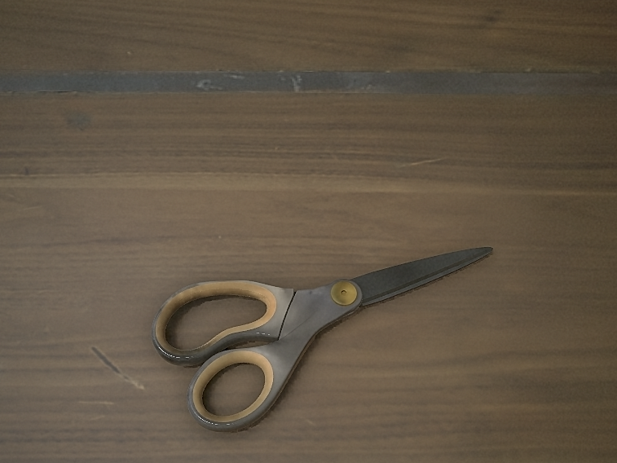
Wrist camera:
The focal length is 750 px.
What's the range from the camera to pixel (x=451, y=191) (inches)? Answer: 18.2 inches.
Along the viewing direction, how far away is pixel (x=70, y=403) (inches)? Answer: 15.4 inches.
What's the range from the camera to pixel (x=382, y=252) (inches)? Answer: 17.3 inches.
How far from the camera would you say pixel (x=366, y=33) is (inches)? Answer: 20.8 inches.
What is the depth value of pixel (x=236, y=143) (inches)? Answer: 18.8 inches.
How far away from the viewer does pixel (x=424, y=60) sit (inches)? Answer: 20.3 inches.
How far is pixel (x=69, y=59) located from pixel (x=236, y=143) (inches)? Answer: 5.4 inches.
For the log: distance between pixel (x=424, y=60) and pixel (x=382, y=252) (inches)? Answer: 6.1 inches.
